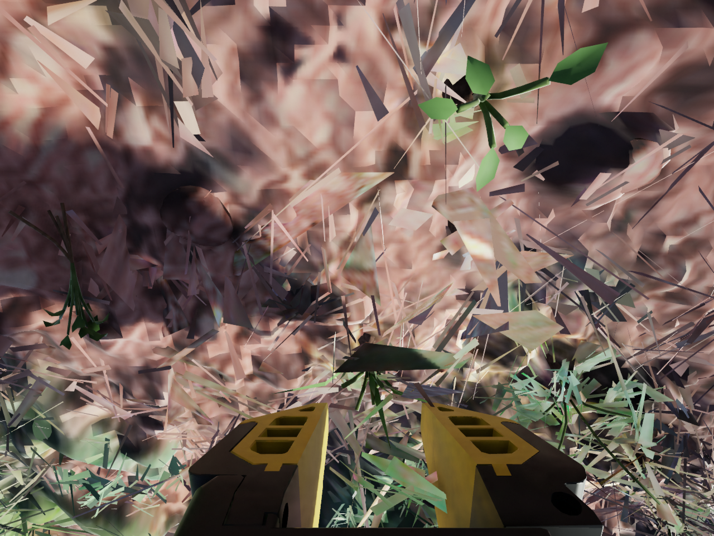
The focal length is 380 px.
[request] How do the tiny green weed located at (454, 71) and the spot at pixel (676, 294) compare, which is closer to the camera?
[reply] The tiny green weed located at (454, 71).
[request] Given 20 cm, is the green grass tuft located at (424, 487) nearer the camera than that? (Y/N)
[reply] Y.
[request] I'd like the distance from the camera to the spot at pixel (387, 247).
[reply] 15.9 cm.
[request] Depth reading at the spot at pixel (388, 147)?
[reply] 13.5 cm.
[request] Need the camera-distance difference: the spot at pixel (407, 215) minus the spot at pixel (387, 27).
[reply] 3.0 cm.
